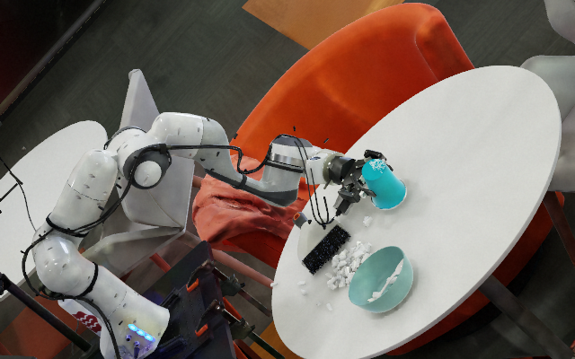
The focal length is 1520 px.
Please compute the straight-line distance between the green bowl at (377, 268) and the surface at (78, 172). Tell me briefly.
Looks like 2.5 feet.
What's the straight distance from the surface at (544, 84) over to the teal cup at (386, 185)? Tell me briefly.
Around 1.5 feet.
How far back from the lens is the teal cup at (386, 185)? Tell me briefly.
The teal cup at (386, 185) sits about 12.2 feet away.
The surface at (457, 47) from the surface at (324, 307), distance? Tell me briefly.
Straight line: 3.2 feet.
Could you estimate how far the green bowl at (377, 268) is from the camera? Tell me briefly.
Maybe 11.9 feet.
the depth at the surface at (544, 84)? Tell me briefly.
12.1 feet from the camera.
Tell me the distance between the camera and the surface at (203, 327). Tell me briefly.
That's 12.5 feet.
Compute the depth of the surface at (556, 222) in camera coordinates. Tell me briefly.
About 13.5 feet.
